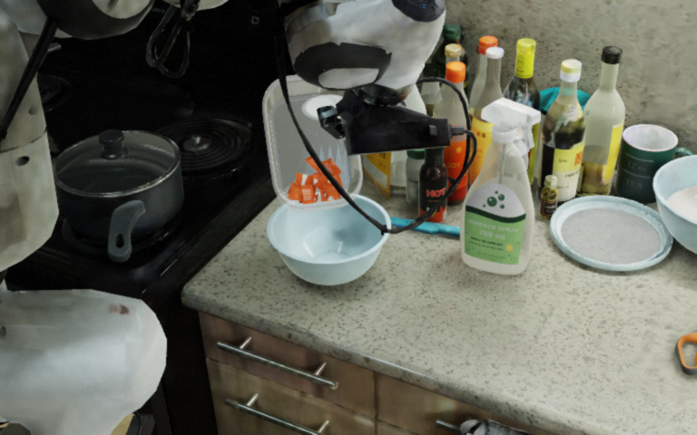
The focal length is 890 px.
Is the cooking pot at pixel (x=168, y=196) at less than 0.58 m from the camera?
Answer: no
What's the depth to the glass lid at pixel (x=157, y=155)?
Answer: approx. 1.36 m
Farther one, the blue bowl at pixel (x=662, y=184) or the spot at (x=184, y=16)?
Answer: the blue bowl at pixel (x=662, y=184)
I want to know how far the clear spray bottle at pixel (x=501, y=216) is from the camera.
Answer: approx. 1.28 m
Under 0.99 m from the camera, the round plate at pixel (x=593, y=225)?
Answer: no
